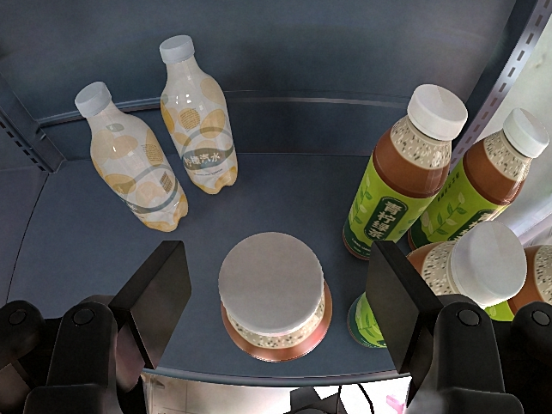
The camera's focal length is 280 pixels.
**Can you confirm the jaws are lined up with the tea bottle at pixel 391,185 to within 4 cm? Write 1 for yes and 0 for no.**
0

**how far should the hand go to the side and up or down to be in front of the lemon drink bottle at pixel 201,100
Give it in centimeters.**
7.4 cm left and 6.6 cm up should do it.

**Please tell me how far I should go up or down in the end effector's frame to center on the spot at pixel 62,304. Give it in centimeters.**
The gripper's vertical error to the spot at pixel 62,304, expressed in its own frame, is 17.1 cm down.

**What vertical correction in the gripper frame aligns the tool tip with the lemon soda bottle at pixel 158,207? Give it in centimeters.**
In the gripper frame, the vertical correction needed to align with the lemon soda bottle at pixel 158,207 is 4.2 cm down.

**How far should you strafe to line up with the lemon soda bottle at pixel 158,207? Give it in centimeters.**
I'd say 13.3 cm left.

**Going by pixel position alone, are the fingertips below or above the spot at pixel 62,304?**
In the photo, the fingertips are above the spot at pixel 62,304.

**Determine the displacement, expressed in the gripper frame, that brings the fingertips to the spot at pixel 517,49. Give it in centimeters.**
The fingertips will meet the spot at pixel 517,49 after a gripper-frame move of 25.0 cm right, 14.5 cm up and 14.7 cm forward.

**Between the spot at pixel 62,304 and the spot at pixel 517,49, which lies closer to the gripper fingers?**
Nearer: the spot at pixel 517,49

